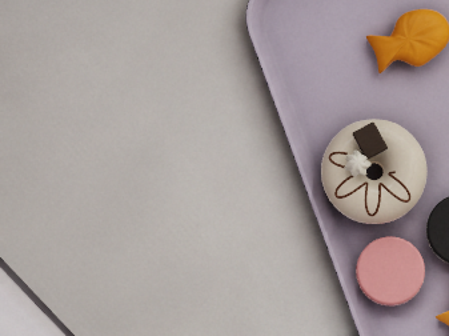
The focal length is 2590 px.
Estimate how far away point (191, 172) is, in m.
1.701
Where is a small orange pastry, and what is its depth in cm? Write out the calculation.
Pixel: (411, 40)
Endpoints: (402, 14), (420, 66)
Apparent size = √((420 − 402)² + (66 − 14)²) = 55 px
Real size ≈ 3.6 cm
Distance from the camera = focal length × real size / apparent size = 2590 × 3.6 / 55 = 169.5 cm
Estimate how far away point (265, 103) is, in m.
1.707
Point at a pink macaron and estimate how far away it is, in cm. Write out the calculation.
Pixel: (397, 259)
Endpoints: (356, 270), (425, 270)
Apparent size = 425 − 356 = 69 px
Real size ≈ 4.5 cm
Distance from the camera = focal length × real size / apparent size = 2590 × 4.5 / 69 = 168.9 cm
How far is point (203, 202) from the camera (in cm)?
169.8
